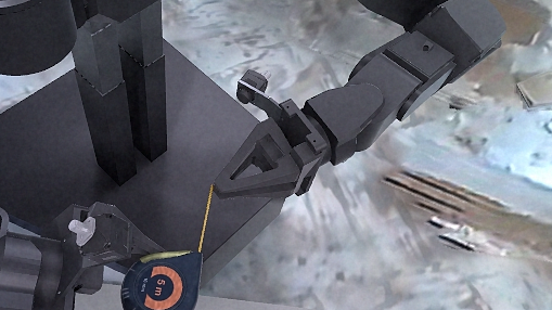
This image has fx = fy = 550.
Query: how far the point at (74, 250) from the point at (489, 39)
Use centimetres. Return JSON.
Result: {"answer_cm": 58.8}
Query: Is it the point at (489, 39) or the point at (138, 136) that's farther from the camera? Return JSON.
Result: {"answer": "point at (138, 136)"}
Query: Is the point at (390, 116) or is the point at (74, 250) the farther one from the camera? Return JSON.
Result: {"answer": "point at (390, 116)"}
